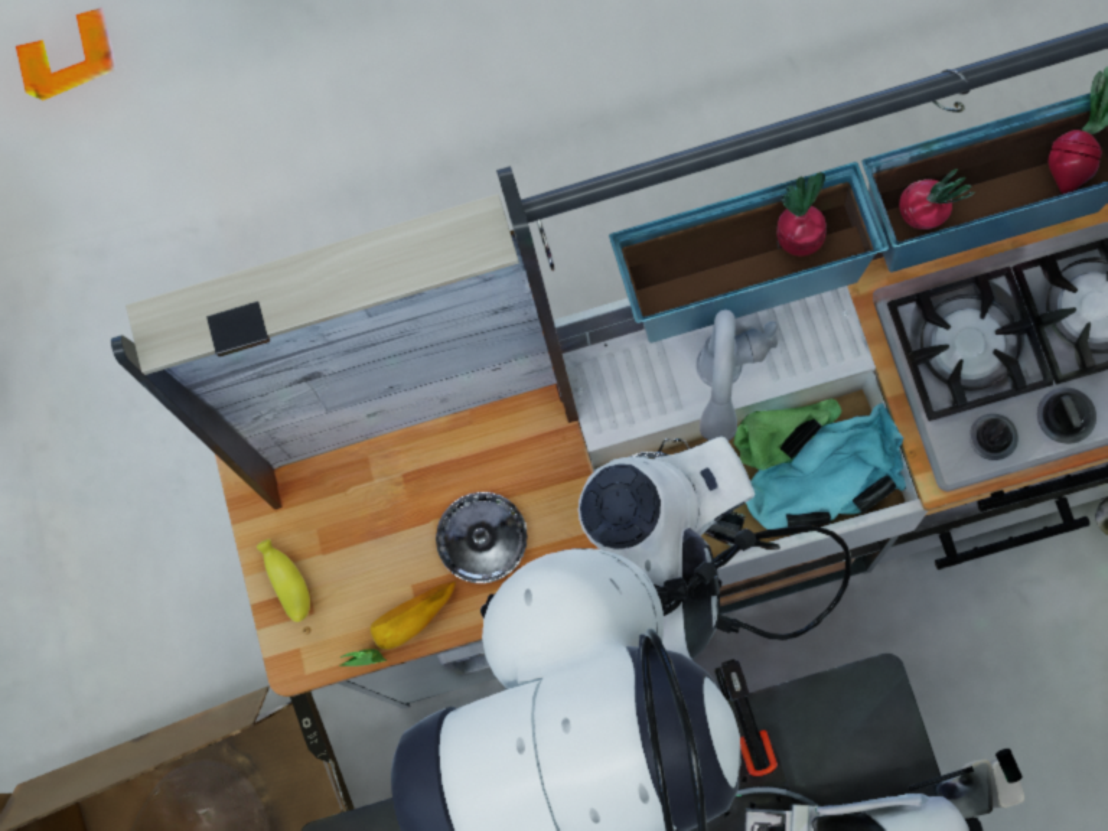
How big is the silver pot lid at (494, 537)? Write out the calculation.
True span ≈ 9.9 cm
Edges: (435, 537), (527, 537)
Span in the image = 527 - 435 = 92 px
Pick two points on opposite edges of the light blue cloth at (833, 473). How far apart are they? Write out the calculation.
True span ≈ 18.2 cm
Edges: (747, 507), (900, 447)
Span in the image = √((900 - 747)² + (507 - 447)²) = 164 px
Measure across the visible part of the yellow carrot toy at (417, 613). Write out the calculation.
True span ≈ 9.9 cm
Edges: (373, 641), (452, 592)
Span in the image = √((452 - 373)² + (641 - 592)²) = 93 px
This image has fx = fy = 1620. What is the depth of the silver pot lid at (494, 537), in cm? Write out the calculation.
Distance = focal length · true span / span in the image = 1620 · 9.9 / 92 = 174.3 cm
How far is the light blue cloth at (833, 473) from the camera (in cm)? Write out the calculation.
Distance = focal length · true span / span in the image = 1620 · 18.2 / 164 = 179.8 cm
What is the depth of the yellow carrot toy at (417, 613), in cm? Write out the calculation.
Distance = focal length · true span / span in the image = 1620 · 9.9 / 93 = 172.5 cm
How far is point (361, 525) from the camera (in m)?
1.754
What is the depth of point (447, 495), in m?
1.754
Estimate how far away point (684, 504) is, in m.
1.375
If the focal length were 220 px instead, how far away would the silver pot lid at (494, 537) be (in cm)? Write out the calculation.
Distance = focal length · true span / span in the image = 220 · 9.9 / 92 = 23.7 cm
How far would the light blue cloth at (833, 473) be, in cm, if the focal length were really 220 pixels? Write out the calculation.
Distance = focal length · true span / span in the image = 220 · 18.2 / 164 = 24.4 cm
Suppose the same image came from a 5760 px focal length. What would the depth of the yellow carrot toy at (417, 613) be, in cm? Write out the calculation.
Distance = focal length · true span / span in the image = 5760 · 9.9 / 93 = 613.2 cm
